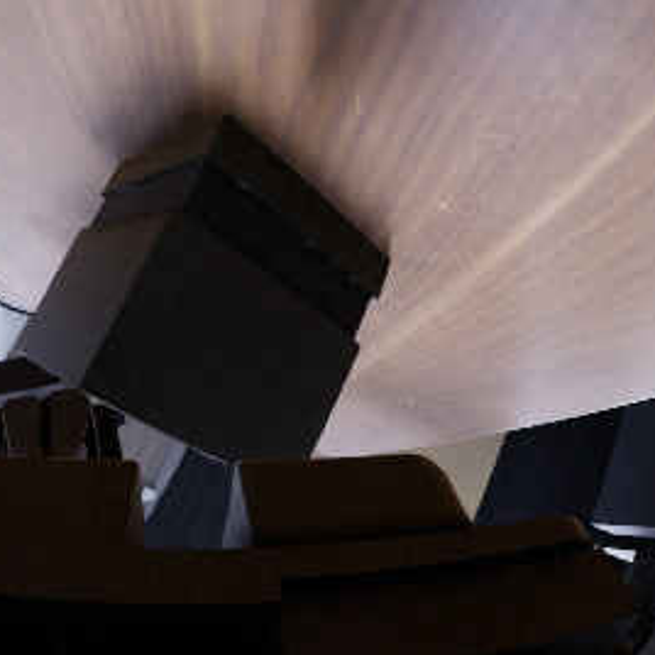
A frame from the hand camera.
camera-nearest of the black box at pixel column 194, row 340 and point column 651, row 507: The black box at pixel column 194, row 340
point column 441, row 536 z-depth: 4 cm
distant one of point column 15, row 91, point column 331, row 565: Point column 15, row 91
